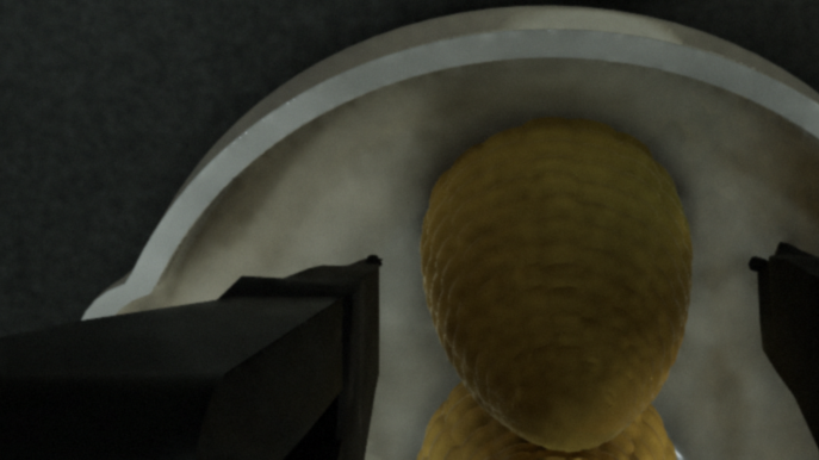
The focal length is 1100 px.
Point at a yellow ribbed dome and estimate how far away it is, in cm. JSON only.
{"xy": [528, 328], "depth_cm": 12.5}
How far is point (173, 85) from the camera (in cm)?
15.5
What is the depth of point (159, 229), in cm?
12.8
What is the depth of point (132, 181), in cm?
16.0
